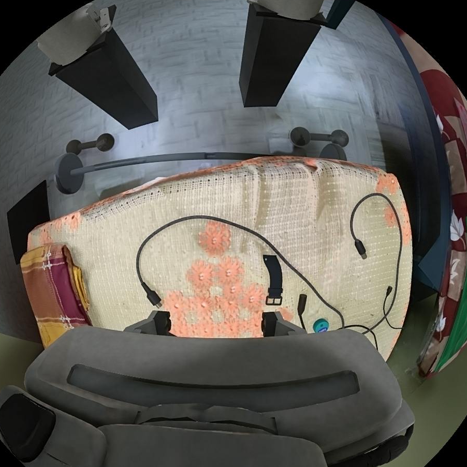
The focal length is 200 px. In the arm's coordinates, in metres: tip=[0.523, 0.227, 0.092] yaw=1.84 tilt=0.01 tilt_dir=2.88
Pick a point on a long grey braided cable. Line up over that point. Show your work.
Long grey braided cable: pixel (152, 296)
Spot straight below the gripper: (219, 268)
Gap right in the picture: about -0.109 m
Gap up in the picture: about -0.046 m
Picture right, in the arm's axes = (cos(yaw), sin(yaw)) = (cos(1.84), sin(1.84)) = (-0.266, 0.964)
Picture up, in the arm's axes = (-sin(yaw), cos(yaw)) = (-0.964, -0.266)
Move = gap right * picture right + gap up * picture up = -0.109 * (-0.266, 0.964) + (-0.046) * (-0.964, -0.266) = (0.073, -0.093) m
Goal = tip + move = (0.523, 0.227) + (0.073, -0.093) = (0.596, 0.134) m
Distance to move = sqrt(0.073^2 + (-0.093)^2) = 0.118 m
Lined up before the move (within 0.02 m)? 0.118 >= 0.02, so no
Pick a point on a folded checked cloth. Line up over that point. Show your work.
Folded checked cloth: pixel (60, 292)
Spot straight below the gripper: (219, 268)
Gap right in the picture: about -0.316 m
Gap up in the picture: about -0.049 m
Picture right, in the arm's axes = (cos(yaw), sin(yaw)) = (cos(1.84), sin(1.84)) = (-0.266, 0.964)
Picture up, in the arm's axes = (-sin(yaw), cos(yaw)) = (-0.964, -0.266)
Move = gap right * picture right + gap up * picture up = -0.316 * (-0.266, 0.964) + (-0.049) * (-0.964, -0.266) = (0.131, -0.292) m
Goal = tip + move = (0.523, 0.227) + (0.131, -0.292) = (0.654, -0.065) m
Distance to move = sqrt(0.131^2 + (-0.292)^2) = 0.320 m
Lined up before the move (within 0.02 m)? 0.320 >= 0.02, so no
